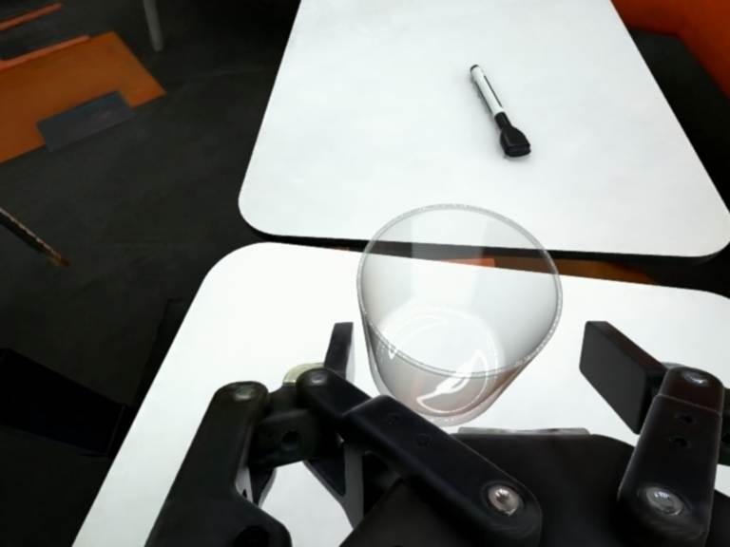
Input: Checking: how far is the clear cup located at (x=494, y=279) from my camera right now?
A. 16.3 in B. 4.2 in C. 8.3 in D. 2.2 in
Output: C
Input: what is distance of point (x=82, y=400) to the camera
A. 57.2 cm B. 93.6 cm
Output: A
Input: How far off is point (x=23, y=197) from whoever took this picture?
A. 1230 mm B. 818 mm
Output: A
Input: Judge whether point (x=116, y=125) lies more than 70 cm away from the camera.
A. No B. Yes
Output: B
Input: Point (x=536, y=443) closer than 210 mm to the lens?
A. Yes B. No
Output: A
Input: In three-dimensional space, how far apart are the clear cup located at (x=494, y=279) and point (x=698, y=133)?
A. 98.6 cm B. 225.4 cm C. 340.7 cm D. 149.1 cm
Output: D
